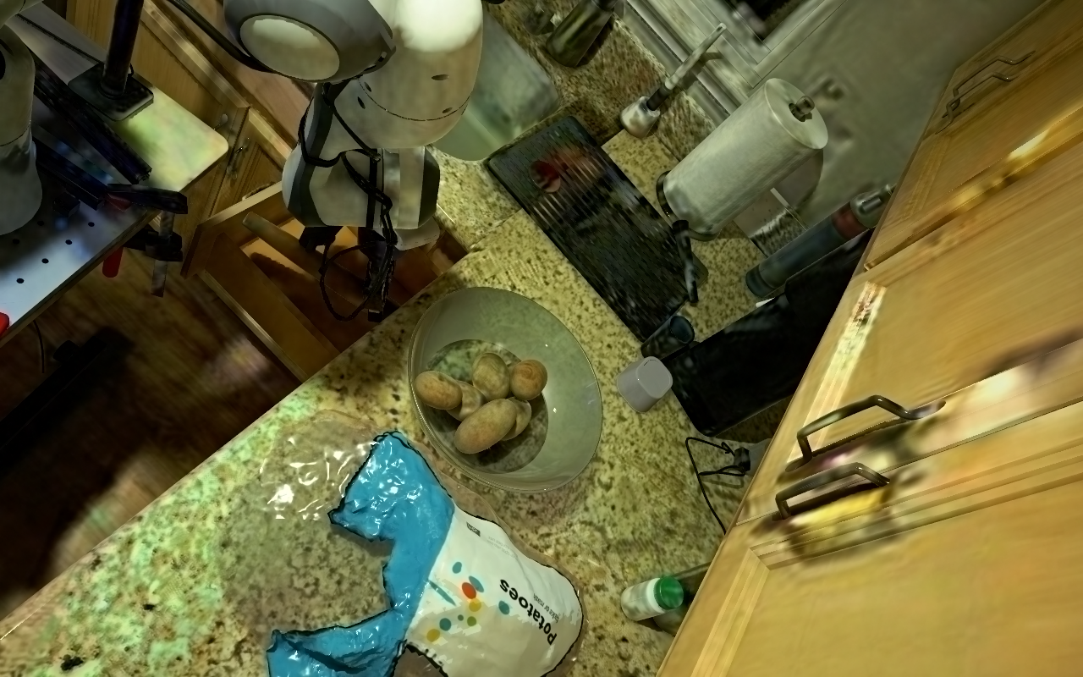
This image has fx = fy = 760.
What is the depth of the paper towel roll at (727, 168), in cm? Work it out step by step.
Actual size ~ 29.0 cm
Edges: (673, 212), (793, 115)
Size in the image = sqrt((793 - 673)**2 + (212 - 115)**2) = 154 px
Depth = focal length * actual size / size in the image = 760 * 29.0 / 154 = 143.1 cm
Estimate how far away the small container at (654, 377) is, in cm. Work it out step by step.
Actual size ~ 9.1 cm
Edges: (625, 401), (662, 363)
Size in the image = sqrt((662 - 625)**2 + (401 - 363)**2) = 53 px
Depth = focal length * actual size / size in the image = 760 * 9.1 / 53 = 130.5 cm
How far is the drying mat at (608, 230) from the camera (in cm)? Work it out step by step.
Actual size ~ 41.8 cm
Edges: (527, 138), (677, 309)
Size in the image = sqrt((677 - 527)**2 + (309 - 138)**2) = 227 px
Depth = focal length * actual size / size in the image = 760 * 41.8 / 227 = 139.9 cm
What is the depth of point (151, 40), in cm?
142.5
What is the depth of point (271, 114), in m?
1.34
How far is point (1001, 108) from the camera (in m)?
0.90
